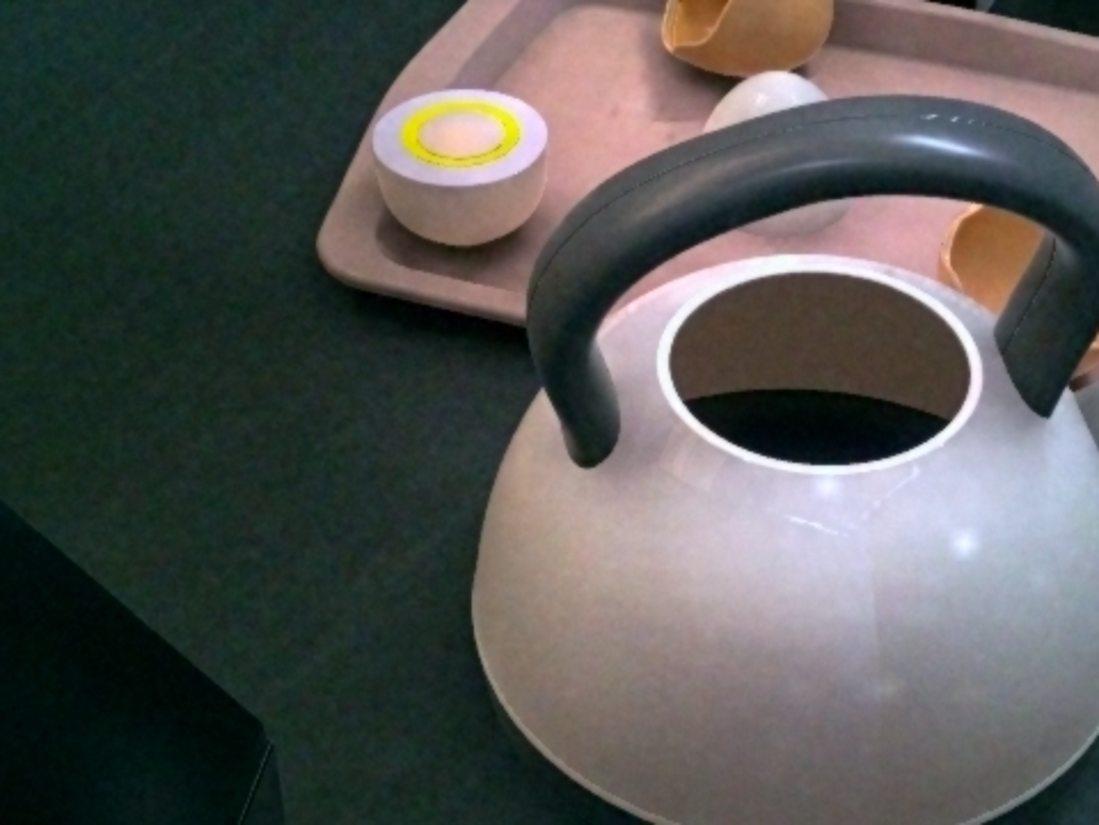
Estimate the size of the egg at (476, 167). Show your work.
Physical span ~ 3.8 cm
Edges: (375, 167), (547, 167)
Apparent span = 547 - 375 = 172 px
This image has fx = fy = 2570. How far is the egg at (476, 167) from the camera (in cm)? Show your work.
Depth = focal length * physical span / apparent span = 2570 * 3.8 / 172 = 56.8 cm
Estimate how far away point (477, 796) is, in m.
0.467
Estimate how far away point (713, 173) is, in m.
0.415
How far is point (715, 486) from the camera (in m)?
0.432
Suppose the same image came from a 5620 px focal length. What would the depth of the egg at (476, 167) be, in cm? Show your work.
Depth = focal length * physical span / apparent span = 5620 * 3.8 / 172 = 124.2 cm
